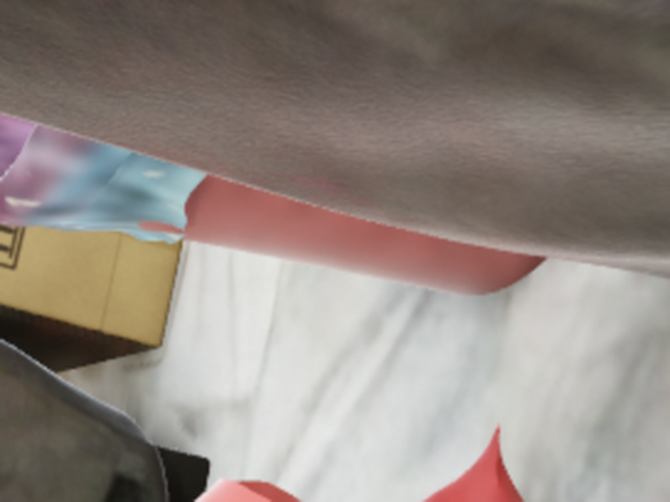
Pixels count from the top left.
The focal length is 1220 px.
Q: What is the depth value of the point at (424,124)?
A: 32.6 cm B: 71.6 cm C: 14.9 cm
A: A
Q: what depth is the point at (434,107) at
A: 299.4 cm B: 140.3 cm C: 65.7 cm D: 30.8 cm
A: D
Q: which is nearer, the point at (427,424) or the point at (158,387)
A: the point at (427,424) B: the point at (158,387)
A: A
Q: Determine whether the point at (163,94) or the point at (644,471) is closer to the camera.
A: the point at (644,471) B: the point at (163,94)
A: B
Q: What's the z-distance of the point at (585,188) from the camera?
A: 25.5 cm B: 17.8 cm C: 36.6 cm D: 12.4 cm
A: C
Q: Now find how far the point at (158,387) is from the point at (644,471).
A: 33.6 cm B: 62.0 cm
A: B
